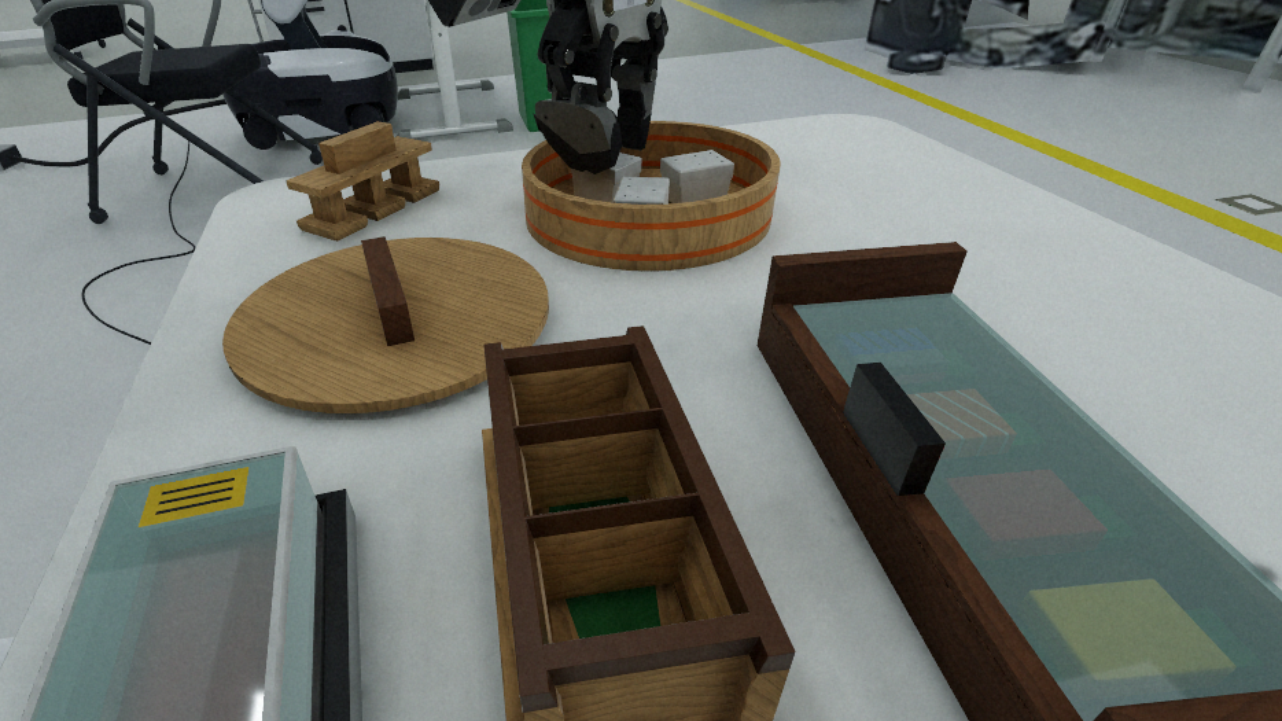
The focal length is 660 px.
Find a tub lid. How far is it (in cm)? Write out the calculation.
Pixel: (415, 330)
Edges: (225, 355), (547, 291)
Size in the image = √((547 − 225)² + (355 − 291)²) = 328 px
Physical size ≈ 17.1 cm
Depth = focal length × physical size ÷ size in the image = 660 × 17.1 ÷ 328 = 34.4 cm
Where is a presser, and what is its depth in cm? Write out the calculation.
Pixel: (365, 147)
Edges: (310, 200), (429, 142)
Size in the image = √((429 − 310)² + (200 − 142)²) = 132 px
Physical size ≈ 10.2 cm
Depth = focal length × physical size ÷ size in the image = 660 × 10.2 ÷ 132 = 51.0 cm
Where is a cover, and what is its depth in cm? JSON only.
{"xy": [177, 684], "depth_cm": 15.9}
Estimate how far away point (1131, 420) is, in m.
0.285
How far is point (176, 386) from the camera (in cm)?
33.5
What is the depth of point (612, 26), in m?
0.390
